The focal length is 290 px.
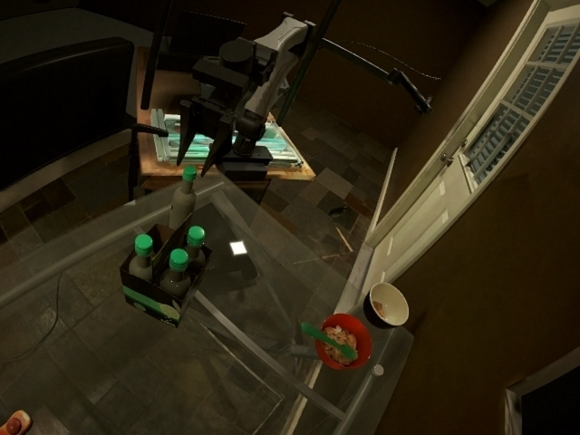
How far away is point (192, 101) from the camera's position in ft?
1.435

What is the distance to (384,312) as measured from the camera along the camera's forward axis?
0.654 meters

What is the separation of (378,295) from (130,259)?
0.549 m

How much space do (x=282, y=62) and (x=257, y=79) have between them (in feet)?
0.749

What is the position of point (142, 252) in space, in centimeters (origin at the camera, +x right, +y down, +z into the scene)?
(-20.0, 4.7, 35.5)

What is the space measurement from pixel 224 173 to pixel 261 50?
1.248 ft

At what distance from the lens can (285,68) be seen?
2.304ft

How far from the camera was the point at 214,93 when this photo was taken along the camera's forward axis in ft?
1.538

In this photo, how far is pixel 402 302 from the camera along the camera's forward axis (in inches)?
25.03

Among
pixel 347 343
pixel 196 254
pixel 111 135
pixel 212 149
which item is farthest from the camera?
pixel 111 135

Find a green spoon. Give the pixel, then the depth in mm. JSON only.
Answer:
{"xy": [349, 351], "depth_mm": 537}

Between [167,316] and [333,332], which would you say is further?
[333,332]

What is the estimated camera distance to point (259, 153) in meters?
0.884

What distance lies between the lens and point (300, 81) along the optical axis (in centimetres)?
105.6

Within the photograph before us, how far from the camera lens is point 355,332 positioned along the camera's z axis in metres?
0.567

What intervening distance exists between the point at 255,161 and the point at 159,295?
0.568 m

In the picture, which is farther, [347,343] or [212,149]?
[347,343]

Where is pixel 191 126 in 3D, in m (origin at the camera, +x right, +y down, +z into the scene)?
(-0.175, -0.162, 0.475)
